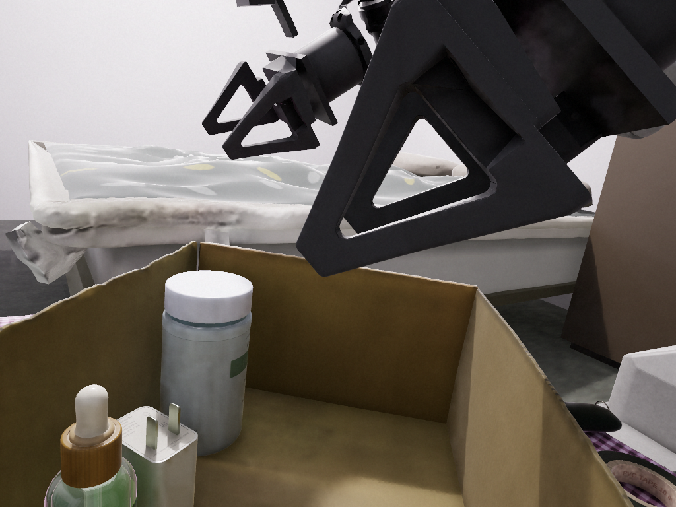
Input: quick check: the point at column 511, row 387 or the point at column 331, row 24 closer to cam?
Output: The point at column 511, row 387
Input: Which lies at the greater depth: the point at column 46, row 376 or the point at column 142, row 344?
Output: The point at column 142, row 344
Input: How far is the point at column 573, row 473 from me, looking through this camera? Roughly is fine.
Output: 14 cm
Input: How far is the point at column 228, row 385 from me, looking through this camera? Roughly is fine.
Output: 25 cm
Input: Camera distance of the point at column 523, row 213? Roughly is fine.
Output: 11 cm
Input: Not the pixel distance, the real one: how far is the point at column 228, row 385 from the point at column 46, row 376? Roughly is fine.
Output: 9 cm
Input: Please estimate how far the point at column 523, row 213 lies from the point at column 573, row 473. Roughly is fine.
Output: 10 cm
